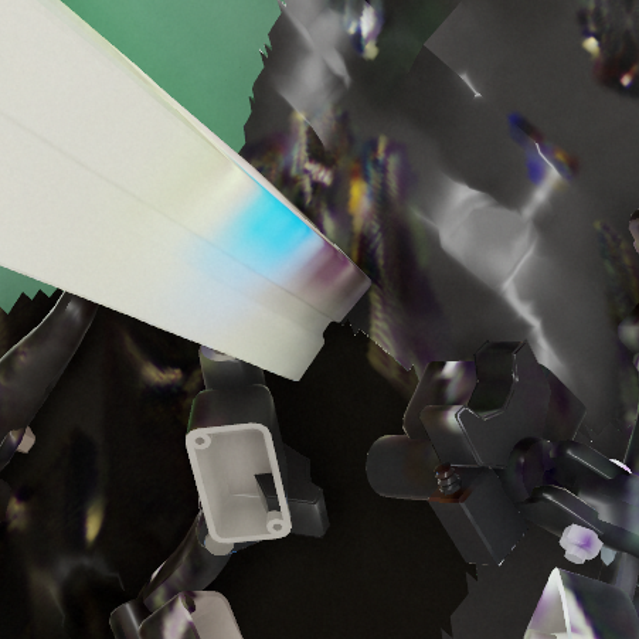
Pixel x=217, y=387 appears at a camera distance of 68 centimeters.
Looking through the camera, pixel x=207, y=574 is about 73 centimeters away.
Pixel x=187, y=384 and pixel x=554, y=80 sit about 17 centimeters from each other.
